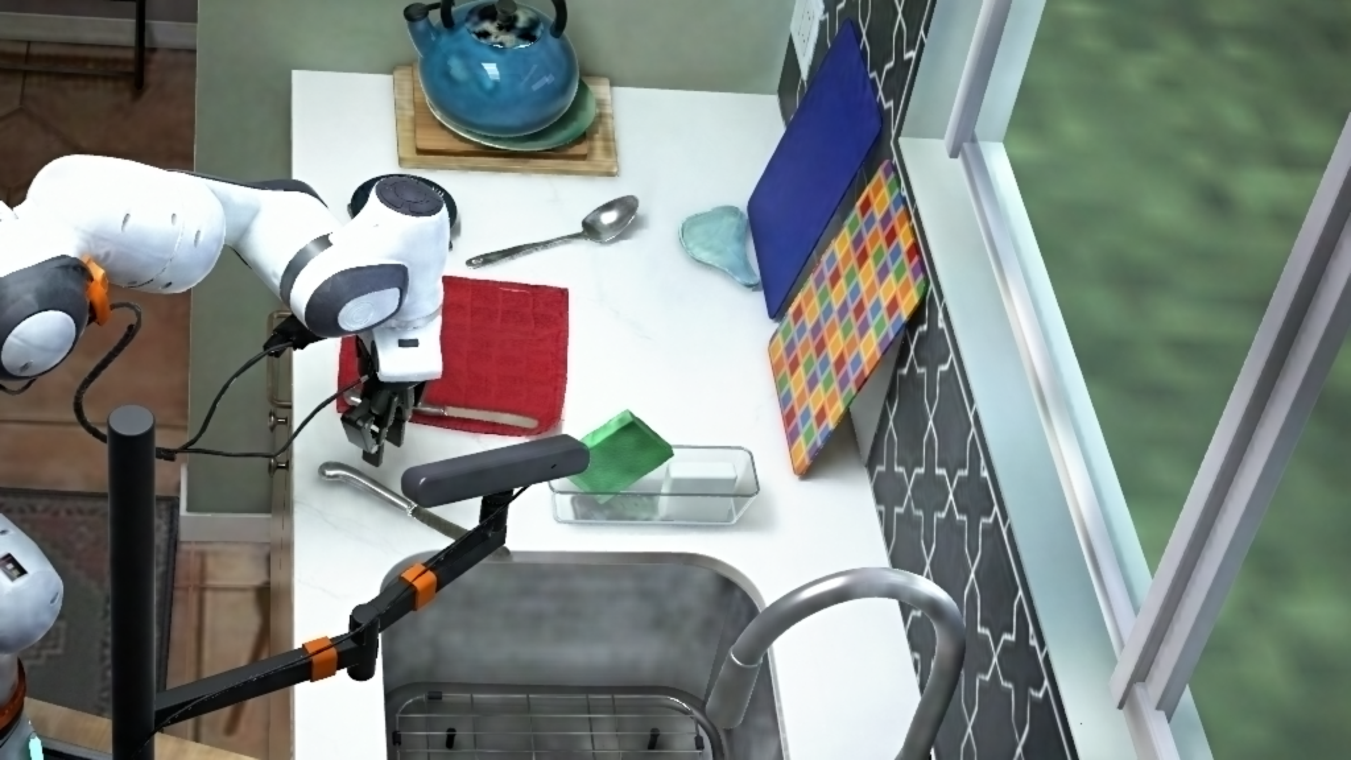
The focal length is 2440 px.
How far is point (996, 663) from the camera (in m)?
2.332
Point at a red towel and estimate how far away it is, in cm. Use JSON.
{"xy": [487, 321], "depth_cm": 289.1}
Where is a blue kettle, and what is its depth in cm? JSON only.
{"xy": [542, 74], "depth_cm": 304.5}
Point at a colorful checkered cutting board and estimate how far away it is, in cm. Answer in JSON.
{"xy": [850, 308], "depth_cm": 274.8}
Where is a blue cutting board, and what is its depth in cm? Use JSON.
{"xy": [777, 199], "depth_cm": 303.2}
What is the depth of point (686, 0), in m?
3.201
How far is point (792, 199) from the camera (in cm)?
298.7
